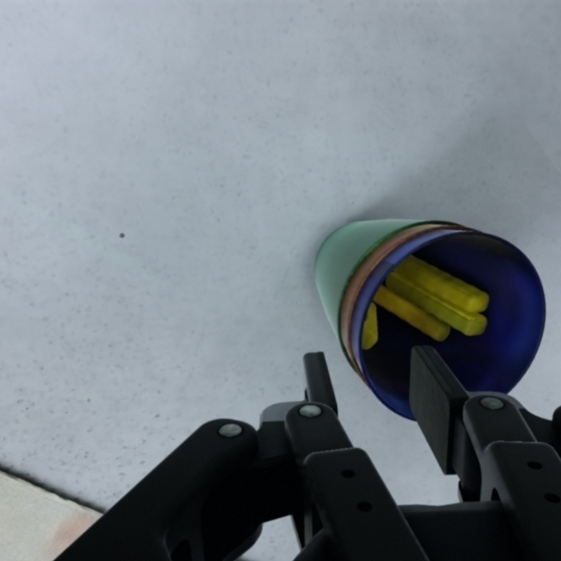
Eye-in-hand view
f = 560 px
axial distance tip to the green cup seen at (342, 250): 0.09 m.
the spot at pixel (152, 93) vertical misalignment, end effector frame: Up: 0.09 m.
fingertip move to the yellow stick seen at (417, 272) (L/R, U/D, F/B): Right: 0.04 m, then up: 0.01 m, then forward: 0.10 m.
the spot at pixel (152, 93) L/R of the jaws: Left.
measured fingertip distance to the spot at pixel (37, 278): 0.18 m.
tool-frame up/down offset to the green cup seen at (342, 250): Up: 0.02 m.
